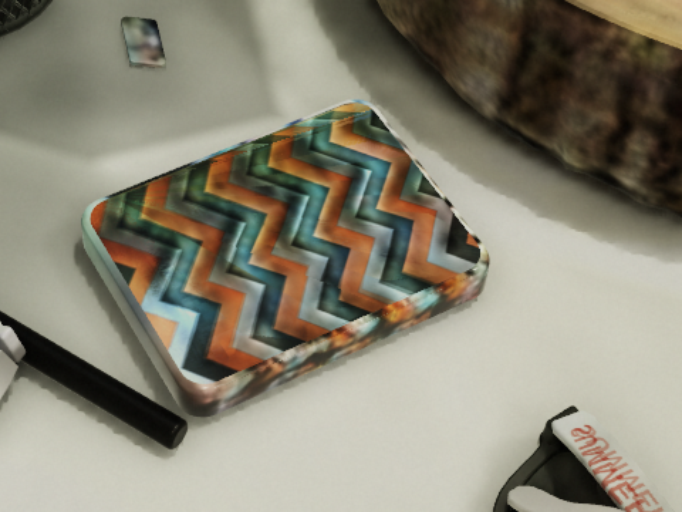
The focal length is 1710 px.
> Jaw opening for the small rectangular block? Use mm.
12 mm
> What depth would a depth sensor at the camera report for the small rectangular block? Use mm.
594 mm
